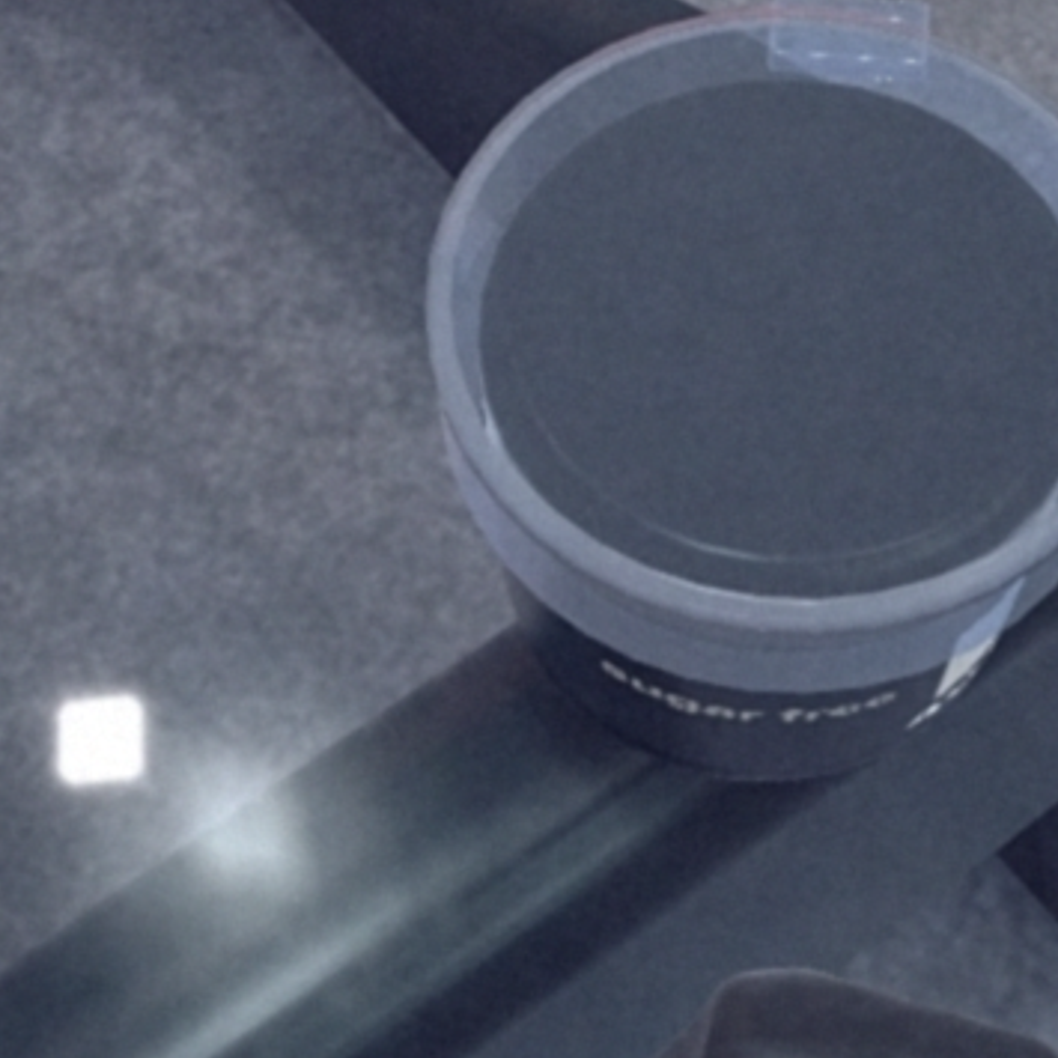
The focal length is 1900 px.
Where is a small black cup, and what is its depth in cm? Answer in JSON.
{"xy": [824, 439], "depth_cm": 17.3}
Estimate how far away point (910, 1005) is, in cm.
5.8
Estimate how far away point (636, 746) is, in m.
0.217
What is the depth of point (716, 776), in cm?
21.6
